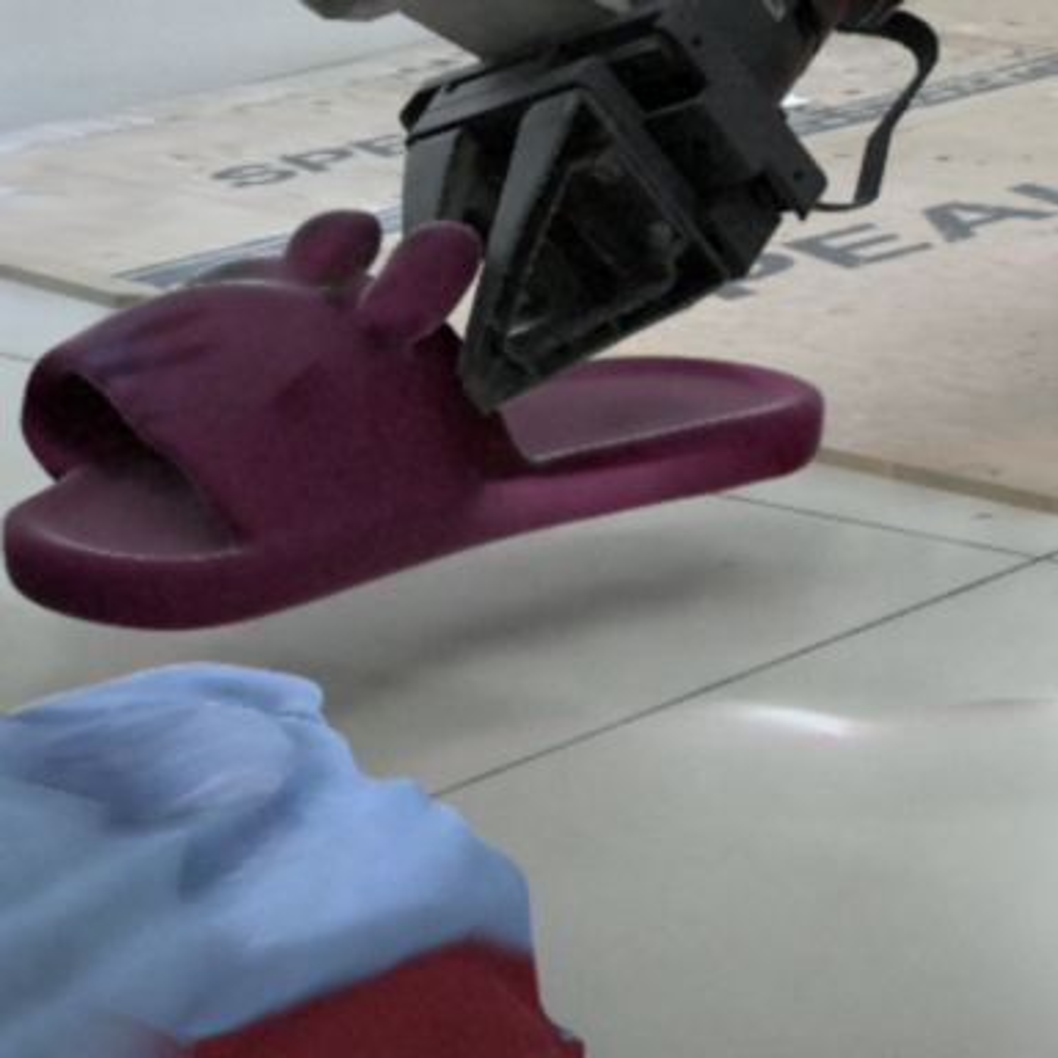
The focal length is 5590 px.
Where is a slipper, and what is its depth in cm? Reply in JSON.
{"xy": [235, 486], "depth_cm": 130.0}
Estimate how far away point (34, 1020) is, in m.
1.016
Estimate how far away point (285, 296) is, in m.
1.335
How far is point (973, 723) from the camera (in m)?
1.302
